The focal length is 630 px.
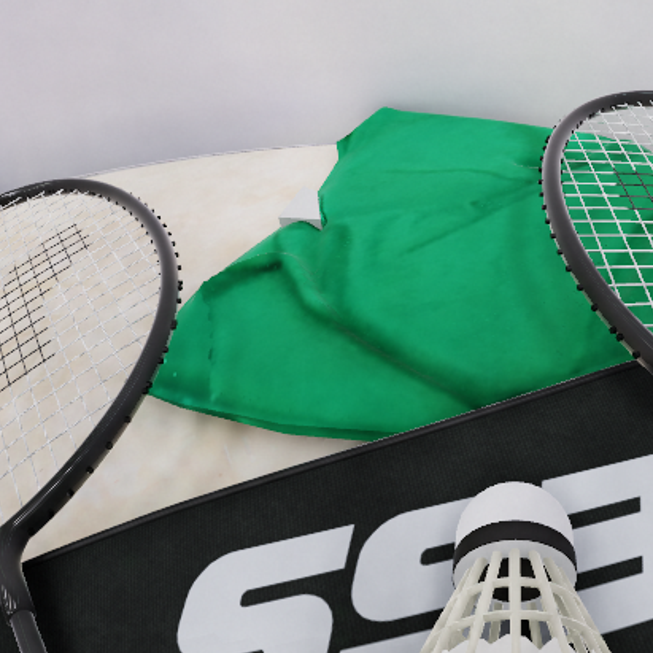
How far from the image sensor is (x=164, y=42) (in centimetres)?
41.3

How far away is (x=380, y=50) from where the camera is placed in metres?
0.379

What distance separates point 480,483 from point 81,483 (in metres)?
0.118

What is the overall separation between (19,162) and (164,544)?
468 mm

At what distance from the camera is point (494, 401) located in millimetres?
196

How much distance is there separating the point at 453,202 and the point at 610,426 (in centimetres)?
15.9

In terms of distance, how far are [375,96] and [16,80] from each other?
296 millimetres

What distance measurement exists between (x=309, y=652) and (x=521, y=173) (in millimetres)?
251

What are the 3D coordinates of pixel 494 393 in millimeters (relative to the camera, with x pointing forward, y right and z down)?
(197, 54, 21)

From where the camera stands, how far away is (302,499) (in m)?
0.167

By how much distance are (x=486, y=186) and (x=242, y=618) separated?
231 mm

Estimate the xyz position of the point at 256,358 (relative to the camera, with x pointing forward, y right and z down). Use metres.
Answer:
(0.238, -0.026, 0.011)

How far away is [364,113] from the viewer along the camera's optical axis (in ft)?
1.352

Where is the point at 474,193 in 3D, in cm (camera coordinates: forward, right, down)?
(29.7, 6.8, -6.6)

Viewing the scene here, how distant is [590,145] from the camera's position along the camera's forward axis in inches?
13.18

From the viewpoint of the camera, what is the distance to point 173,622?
0.487ft

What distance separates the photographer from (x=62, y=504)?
0.175 m

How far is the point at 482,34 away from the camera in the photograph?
352 mm
